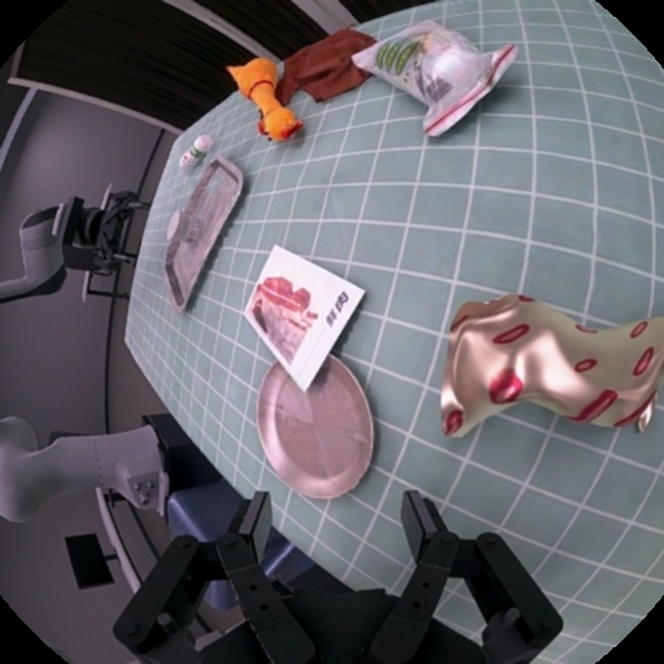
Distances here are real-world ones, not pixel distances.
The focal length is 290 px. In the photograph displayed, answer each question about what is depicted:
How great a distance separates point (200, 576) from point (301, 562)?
0.530 m

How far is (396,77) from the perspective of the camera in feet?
0.625

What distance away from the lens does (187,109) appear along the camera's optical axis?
0.814 meters

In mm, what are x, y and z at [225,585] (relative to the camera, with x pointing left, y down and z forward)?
(181, 430, 339)

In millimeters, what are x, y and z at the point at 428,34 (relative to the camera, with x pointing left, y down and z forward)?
(-86, -266, 153)

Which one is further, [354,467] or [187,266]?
[187,266]

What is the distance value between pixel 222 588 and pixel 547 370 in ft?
1.838

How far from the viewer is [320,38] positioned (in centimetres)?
44.2

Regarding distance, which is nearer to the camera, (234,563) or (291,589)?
(234,563)

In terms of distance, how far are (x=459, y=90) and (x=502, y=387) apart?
22.3 centimetres

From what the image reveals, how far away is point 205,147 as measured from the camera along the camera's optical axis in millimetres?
470

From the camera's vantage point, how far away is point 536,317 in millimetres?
107

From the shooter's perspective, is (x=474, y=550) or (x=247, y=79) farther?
(x=247, y=79)

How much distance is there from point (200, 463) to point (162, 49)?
1265mm

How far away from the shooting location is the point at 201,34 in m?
0.516

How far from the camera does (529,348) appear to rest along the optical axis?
10.1 cm

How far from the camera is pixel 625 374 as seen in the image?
0.076 meters
